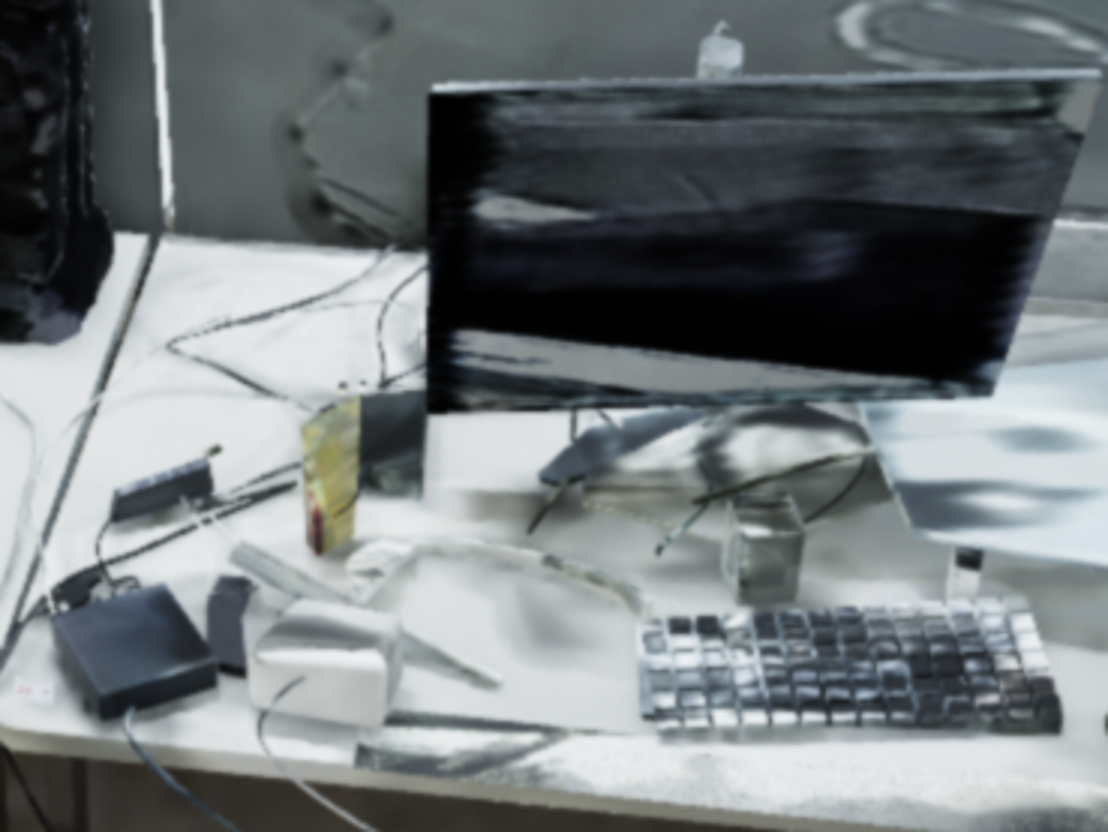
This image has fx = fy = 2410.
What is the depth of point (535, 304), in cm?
228.1
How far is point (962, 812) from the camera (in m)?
2.030
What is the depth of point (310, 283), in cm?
270.4
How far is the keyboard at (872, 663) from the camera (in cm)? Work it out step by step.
True span ≈ 36.1 cm
Opposite edges: (636, 663), (1047, 663)
Apparent span = 1047 - 636 = 411 px
Distance from the camera = focal length * true span / apparent span = 2410 * 36.1 / 411 = 211.7 cm
